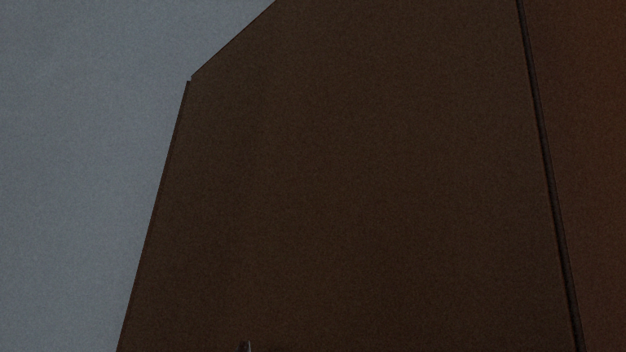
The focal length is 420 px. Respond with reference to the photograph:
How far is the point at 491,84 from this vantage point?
3.49 inches

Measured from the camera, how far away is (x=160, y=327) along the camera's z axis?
163 mm

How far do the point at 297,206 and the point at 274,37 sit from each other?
0.089m

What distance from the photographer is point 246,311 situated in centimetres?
12.5

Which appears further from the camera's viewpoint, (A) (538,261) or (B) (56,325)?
(B) (56,325)

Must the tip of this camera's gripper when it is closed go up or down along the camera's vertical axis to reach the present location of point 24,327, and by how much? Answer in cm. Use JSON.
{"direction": "down", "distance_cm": 4.2}

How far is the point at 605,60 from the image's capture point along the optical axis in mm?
82

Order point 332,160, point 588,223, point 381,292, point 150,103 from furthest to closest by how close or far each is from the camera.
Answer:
point 150,103
point 332,160
point 381,292
point 588,223

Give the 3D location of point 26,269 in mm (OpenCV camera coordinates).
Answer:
(-179, 58, 264)

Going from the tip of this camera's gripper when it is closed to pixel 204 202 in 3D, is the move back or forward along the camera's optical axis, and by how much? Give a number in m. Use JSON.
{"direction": "forward", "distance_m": 0.072}

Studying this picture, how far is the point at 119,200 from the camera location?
286 mm

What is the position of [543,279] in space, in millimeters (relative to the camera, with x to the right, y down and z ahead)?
(37, 17, 67)

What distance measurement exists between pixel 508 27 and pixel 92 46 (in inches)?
13.45

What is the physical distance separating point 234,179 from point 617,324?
0.414 feet

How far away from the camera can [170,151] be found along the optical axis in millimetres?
233

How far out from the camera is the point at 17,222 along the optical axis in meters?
0.276

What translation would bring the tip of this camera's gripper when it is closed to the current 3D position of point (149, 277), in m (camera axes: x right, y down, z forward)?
(-0.060, -0.002, 0.087)

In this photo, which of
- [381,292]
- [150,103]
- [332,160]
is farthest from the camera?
[150,103]

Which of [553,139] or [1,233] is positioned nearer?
[553,139]

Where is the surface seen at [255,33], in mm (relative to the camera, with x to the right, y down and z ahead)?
(-27, -67, 199)

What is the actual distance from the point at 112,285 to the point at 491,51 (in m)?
0.254

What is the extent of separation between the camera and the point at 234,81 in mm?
197

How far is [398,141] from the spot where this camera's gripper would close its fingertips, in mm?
65

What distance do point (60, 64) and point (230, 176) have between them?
0.252m

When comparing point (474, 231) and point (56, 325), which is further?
point (56, 325)

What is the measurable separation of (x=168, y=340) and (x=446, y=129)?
125 mm

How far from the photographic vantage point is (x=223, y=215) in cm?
15.7
